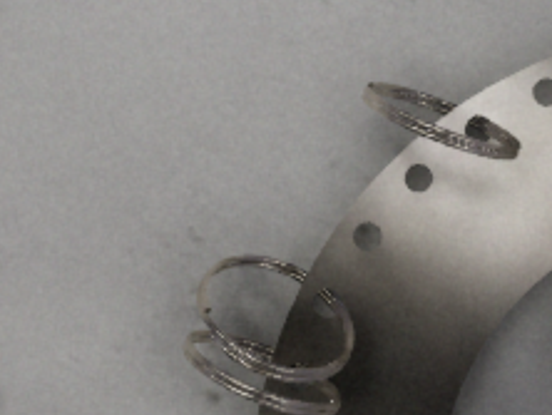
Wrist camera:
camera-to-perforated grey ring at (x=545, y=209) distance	0.179 meters
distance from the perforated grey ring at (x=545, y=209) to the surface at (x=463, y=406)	0.032 meters
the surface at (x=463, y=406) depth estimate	0.183 meters
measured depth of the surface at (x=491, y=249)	0.179 meters
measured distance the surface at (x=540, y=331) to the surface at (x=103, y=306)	0.065 meters
